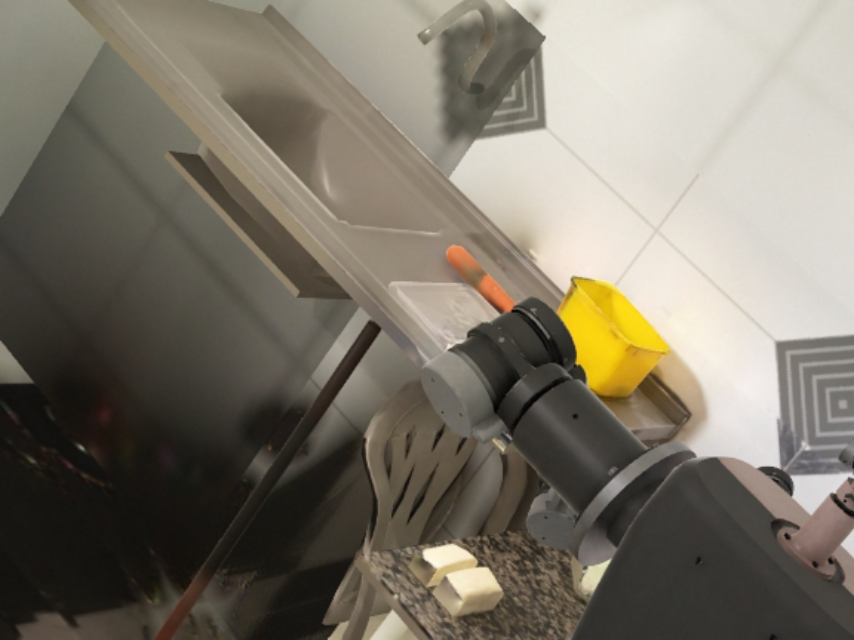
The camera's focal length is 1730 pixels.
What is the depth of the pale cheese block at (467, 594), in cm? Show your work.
True span ≈ 6.0 cm
Opposite edges: (463, 569), (471, 613)
Span in pixels = √((471 − 463)² + (613 − 569)²) = 45 px
Distance = focal length × true span / span in pixels = 1730 × 6.0 / 45 = 230.7 cm
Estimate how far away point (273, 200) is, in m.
2.650
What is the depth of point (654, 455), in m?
1.752
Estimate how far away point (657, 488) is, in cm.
177.4
